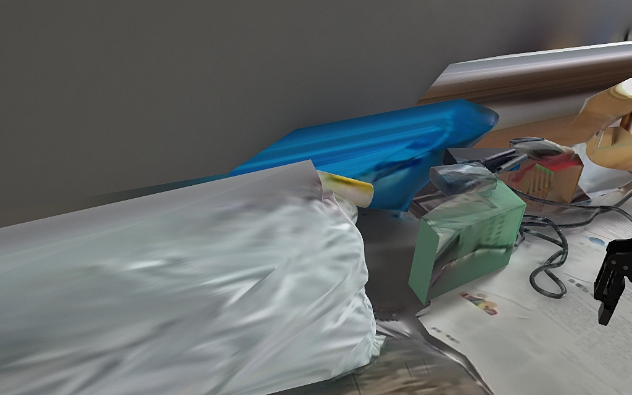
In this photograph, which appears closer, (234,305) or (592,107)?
(234,305)

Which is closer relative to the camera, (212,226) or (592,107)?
(212,226)

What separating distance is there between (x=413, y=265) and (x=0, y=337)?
0.426 meters

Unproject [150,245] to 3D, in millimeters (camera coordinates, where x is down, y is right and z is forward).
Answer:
(40, -138, 498)

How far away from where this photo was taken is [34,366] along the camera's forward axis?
1.427 ft

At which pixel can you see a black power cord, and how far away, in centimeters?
(557, 229), 78.2 centimeters

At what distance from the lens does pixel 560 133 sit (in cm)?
85.2

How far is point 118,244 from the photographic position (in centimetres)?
49.5

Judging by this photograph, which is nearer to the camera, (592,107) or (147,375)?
(147,375)

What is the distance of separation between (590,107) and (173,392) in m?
0.685

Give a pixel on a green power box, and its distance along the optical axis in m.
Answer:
(465, 223), 0.654 m

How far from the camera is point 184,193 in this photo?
56.5 cm

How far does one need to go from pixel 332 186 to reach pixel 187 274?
0.725 ft

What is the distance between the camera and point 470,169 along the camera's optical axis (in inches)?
28.36

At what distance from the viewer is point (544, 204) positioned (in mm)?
859

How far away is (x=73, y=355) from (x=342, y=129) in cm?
52.2

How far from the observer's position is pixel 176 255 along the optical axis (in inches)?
19.45

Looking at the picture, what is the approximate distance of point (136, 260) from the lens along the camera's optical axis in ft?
1.607

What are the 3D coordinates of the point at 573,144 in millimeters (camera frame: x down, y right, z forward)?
(-77, 375, 869)
